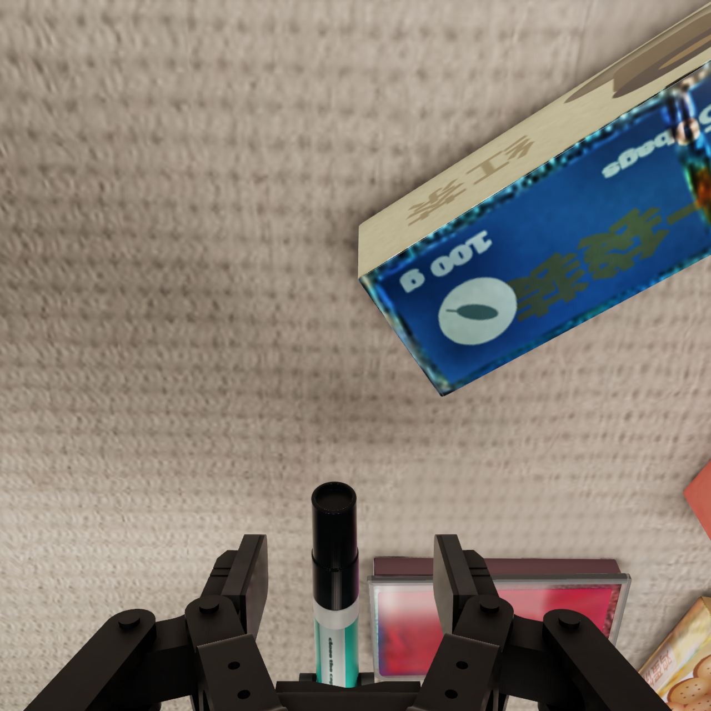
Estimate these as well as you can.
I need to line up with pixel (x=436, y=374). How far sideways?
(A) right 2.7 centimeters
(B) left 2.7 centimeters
(A)
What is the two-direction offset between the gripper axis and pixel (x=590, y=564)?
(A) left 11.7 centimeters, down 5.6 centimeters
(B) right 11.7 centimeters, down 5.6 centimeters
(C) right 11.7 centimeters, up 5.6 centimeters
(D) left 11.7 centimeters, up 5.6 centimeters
(B)
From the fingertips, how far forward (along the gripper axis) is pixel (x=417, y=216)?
1.1 centimeters
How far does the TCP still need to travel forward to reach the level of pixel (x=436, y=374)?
0.8 centimeters
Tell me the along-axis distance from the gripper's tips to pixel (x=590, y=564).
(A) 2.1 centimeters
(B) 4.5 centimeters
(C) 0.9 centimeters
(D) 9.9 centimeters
(D)
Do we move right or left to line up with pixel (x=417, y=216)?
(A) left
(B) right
(B)
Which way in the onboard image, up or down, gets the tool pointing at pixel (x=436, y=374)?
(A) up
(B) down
(A)
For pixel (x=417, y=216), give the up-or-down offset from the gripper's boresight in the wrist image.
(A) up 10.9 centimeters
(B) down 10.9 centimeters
(A)
